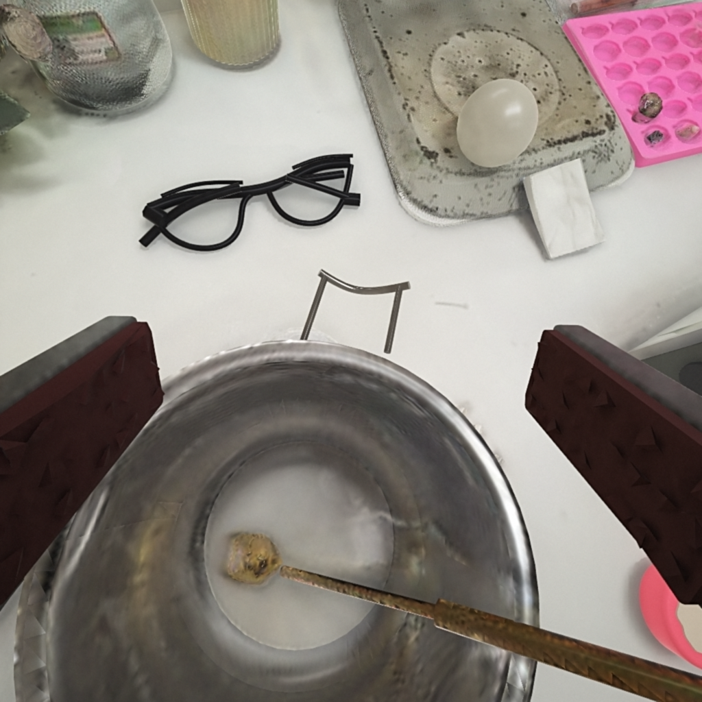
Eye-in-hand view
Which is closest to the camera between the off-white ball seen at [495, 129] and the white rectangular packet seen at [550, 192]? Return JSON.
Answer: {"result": "off-white ball"}
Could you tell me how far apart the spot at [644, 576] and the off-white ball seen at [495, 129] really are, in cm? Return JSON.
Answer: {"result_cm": 26.5}
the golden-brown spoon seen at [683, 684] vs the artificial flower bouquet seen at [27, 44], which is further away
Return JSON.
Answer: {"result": "artificial flower bouquet"}
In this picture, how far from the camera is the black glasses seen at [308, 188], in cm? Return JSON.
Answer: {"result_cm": 25.3}
